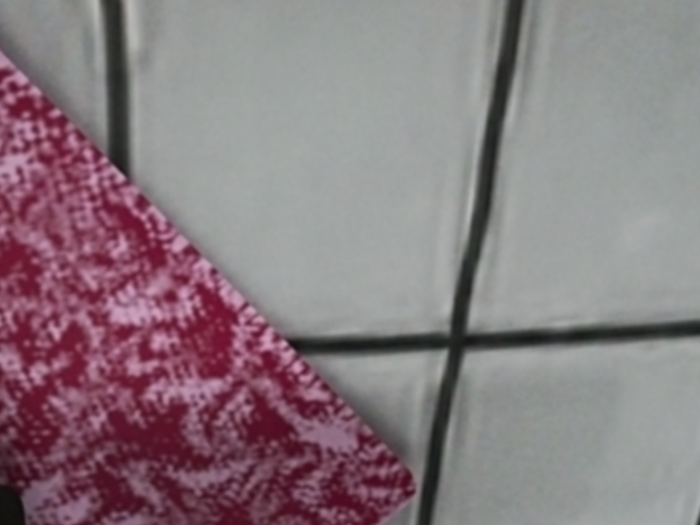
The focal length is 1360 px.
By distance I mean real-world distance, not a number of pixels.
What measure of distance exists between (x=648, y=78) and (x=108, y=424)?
0.067 metres

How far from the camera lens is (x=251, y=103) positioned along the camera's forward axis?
0.131 meters

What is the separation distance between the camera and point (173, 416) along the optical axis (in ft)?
0.471

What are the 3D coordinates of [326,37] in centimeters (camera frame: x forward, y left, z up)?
(13.0, 0.2, 2.2)

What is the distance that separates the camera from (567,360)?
156 mm

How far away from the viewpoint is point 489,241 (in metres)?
0.146

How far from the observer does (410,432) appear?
15.5cm

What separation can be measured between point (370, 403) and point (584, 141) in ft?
0.122

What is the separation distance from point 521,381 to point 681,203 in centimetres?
2.7

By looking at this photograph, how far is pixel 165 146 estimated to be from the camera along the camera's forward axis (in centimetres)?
13.1

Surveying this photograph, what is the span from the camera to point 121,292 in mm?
136

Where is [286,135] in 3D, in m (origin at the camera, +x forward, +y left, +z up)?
(0.134, 0.006, 0.012)

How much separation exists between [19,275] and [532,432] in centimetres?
6.3

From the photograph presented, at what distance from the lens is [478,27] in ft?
0.440

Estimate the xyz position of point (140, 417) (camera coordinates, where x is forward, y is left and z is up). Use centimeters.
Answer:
(14.3, 2.2, -1.6)

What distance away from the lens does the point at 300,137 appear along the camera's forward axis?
13.4 cm
